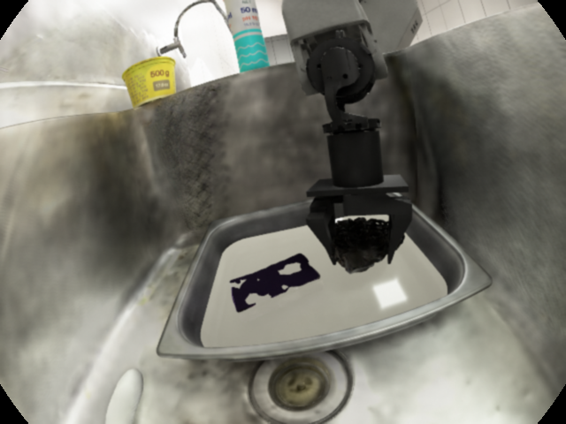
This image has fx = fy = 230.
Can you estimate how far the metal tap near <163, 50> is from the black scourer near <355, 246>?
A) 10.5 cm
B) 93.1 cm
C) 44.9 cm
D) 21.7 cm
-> B
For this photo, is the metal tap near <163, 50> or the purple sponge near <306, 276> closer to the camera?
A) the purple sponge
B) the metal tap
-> A
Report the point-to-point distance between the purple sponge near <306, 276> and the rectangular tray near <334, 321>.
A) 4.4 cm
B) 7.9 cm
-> B
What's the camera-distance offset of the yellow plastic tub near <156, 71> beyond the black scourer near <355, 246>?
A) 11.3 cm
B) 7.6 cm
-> B
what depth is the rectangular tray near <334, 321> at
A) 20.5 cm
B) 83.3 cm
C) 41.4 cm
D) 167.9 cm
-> A
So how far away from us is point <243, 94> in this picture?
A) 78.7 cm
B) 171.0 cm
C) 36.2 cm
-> C
